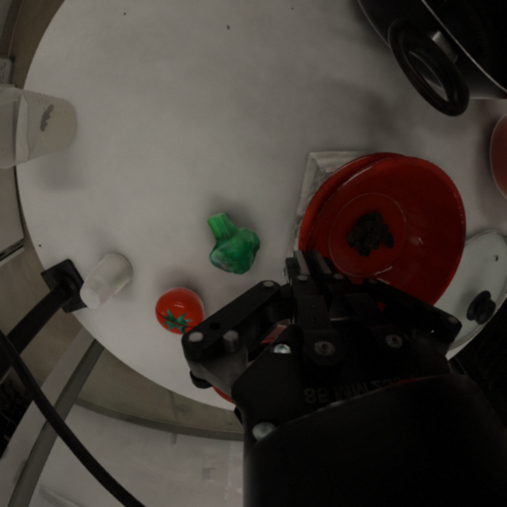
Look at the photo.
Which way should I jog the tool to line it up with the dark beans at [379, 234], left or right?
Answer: right
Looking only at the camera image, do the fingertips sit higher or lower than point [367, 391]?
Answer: higher
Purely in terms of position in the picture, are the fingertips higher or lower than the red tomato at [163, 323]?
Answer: higher
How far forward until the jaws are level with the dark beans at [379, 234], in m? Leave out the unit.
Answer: 0.048
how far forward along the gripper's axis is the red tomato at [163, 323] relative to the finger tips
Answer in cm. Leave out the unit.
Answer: 5.4
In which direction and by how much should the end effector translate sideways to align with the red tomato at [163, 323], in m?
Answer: 0.139 to the left
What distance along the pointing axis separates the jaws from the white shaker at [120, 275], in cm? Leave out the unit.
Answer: 7.2
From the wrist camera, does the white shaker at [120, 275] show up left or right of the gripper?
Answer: left
